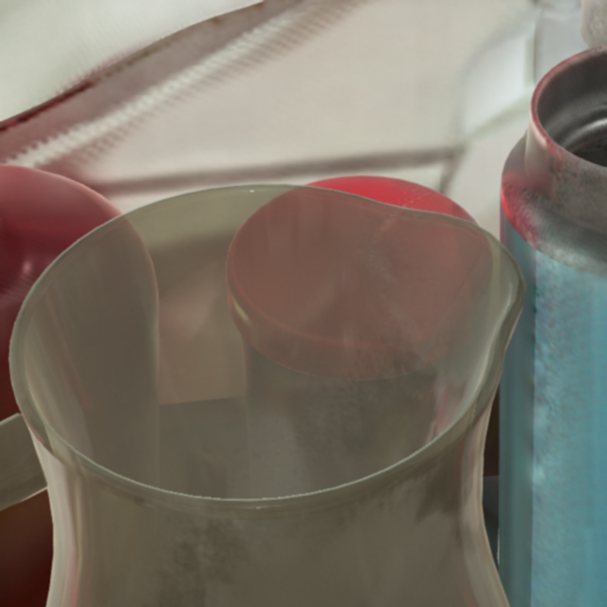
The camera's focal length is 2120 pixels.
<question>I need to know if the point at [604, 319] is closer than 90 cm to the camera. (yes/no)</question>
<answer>yes</answer>
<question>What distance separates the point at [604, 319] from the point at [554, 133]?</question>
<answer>I'd say 4.5 cm.</answer>
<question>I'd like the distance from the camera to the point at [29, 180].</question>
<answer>Close to 53.1 cm.</answer>
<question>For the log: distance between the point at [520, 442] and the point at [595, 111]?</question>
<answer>That's roughly 7.5 cm.</answer>
